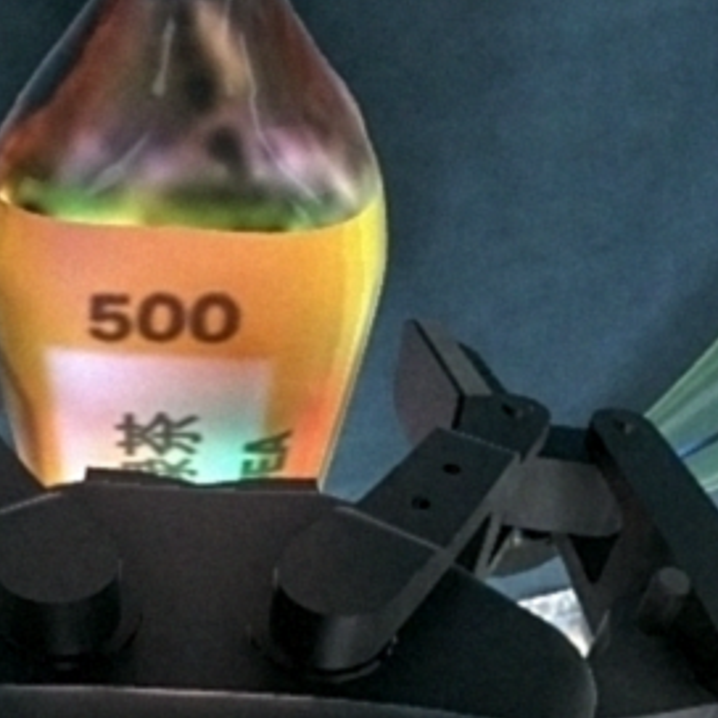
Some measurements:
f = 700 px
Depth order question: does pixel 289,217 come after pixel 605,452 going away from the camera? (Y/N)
N
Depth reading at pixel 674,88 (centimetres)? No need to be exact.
15
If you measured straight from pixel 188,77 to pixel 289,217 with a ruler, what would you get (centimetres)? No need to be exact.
2
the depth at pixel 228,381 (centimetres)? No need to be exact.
10
